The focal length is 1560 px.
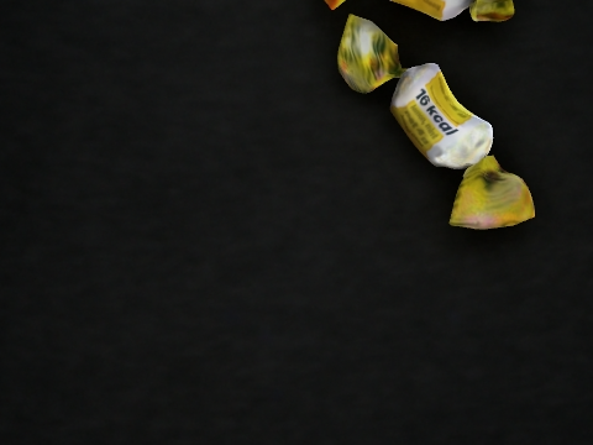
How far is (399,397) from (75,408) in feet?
0.23

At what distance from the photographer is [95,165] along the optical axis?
13.86 inches

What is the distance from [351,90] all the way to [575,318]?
72 mm

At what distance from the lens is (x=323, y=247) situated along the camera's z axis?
1.154ft

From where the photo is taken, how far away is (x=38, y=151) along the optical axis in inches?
13.85

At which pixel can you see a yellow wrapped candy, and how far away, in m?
(452, 134), 0.344 m

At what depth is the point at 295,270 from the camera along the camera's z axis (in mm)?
351

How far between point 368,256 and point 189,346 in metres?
0.04

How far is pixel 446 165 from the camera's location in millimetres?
350

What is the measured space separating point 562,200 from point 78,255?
0.362 feet

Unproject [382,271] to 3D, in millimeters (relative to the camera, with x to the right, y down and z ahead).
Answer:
(19, 11, 352)

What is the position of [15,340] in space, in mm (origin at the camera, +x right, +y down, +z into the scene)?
(-62, 26, 346)

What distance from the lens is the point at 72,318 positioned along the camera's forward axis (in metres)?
0.35

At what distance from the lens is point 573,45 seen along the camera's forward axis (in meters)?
0.36

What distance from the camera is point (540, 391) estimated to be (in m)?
0.35
